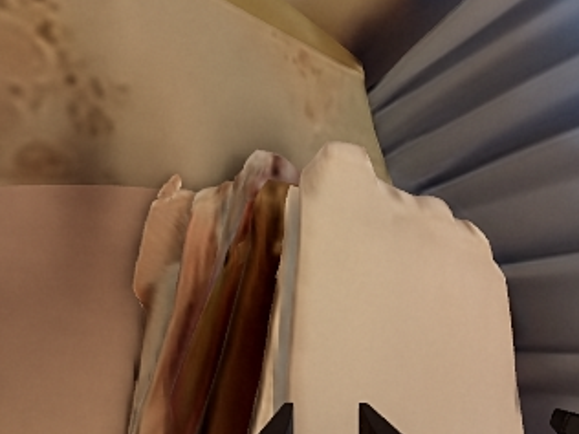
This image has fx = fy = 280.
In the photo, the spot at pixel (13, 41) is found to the left of the gripper.
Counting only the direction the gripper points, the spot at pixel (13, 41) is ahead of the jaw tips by 0.13 m.
